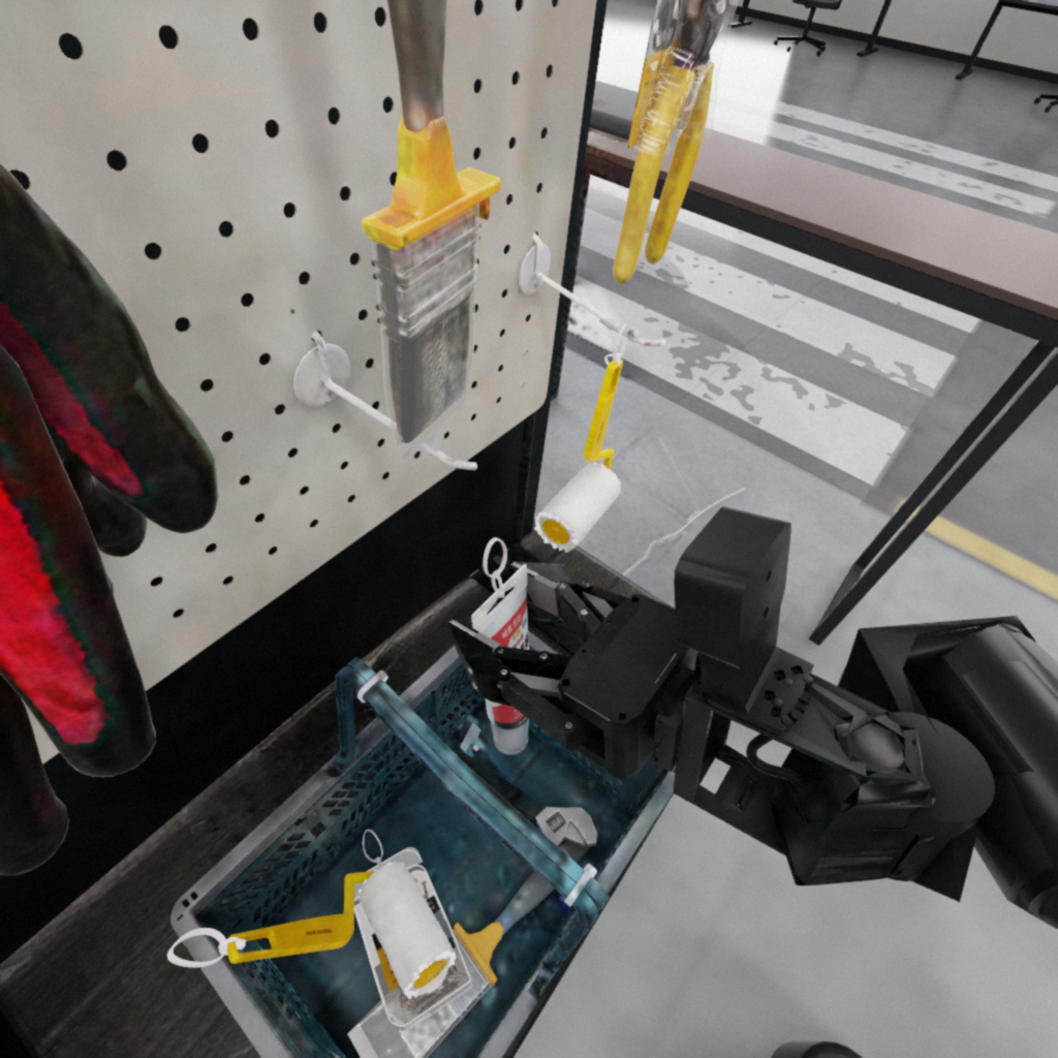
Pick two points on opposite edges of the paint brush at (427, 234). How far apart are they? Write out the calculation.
True span ≈ 13.0 cm
Edge pixels: (400, 462), (444, 93)
Span in the image = √((444 - 400)² + (462 - 93)²) = 372 px
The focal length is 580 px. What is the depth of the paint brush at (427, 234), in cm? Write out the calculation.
Distance from the camera = focal length · true span / span in the image = 580 · 13.0 / 372 = 20.3 cm
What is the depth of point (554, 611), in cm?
38.3
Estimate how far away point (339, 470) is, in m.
0.350
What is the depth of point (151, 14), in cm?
17.7
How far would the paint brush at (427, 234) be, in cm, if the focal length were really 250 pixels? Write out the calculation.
Distance from the camera = focal length · true span / span in the image = 250 · 13.0 / 372 = 8.7 cm
